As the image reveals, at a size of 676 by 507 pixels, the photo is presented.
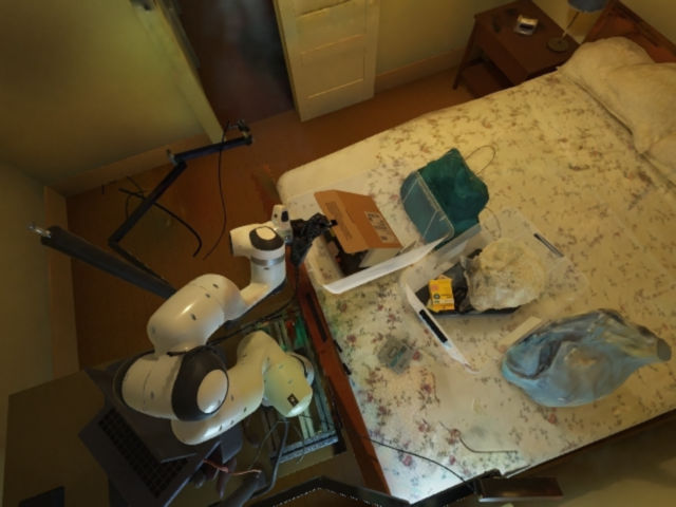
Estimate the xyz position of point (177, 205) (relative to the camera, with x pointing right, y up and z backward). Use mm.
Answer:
(-1236, 371, -2417)

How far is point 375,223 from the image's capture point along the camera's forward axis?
1.199 metres

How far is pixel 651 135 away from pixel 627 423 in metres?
1.271

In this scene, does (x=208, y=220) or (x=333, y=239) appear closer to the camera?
(x=333, y=239)

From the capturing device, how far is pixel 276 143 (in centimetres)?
260.8

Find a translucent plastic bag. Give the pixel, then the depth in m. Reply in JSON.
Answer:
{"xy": [526, 265], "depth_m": 1.084}

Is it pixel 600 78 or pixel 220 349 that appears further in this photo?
pixel 600 78

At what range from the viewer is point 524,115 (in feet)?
5.316

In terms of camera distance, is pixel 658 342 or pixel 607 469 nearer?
pixel 658 342

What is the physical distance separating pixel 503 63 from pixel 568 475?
2430 mm

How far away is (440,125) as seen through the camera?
5.308 feet

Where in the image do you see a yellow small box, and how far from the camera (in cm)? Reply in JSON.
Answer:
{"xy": [446, 301], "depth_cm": 115.1}

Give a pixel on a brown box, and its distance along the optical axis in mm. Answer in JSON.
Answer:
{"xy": [368, 226], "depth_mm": 1146}

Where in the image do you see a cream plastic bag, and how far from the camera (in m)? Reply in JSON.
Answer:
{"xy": [495, 290], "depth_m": 1.126}

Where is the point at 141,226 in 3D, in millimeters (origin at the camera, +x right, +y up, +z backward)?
(-1485, 203, -2360)

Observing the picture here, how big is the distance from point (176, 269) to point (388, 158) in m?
1.646

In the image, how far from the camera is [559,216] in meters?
1.407

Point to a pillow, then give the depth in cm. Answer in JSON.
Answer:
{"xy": [586, 72], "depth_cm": 163.0}

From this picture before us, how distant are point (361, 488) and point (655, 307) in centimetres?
133.8

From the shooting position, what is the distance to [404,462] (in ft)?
3.516

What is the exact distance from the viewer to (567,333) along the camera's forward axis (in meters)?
0.981

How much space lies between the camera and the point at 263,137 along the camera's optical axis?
103.74 inches
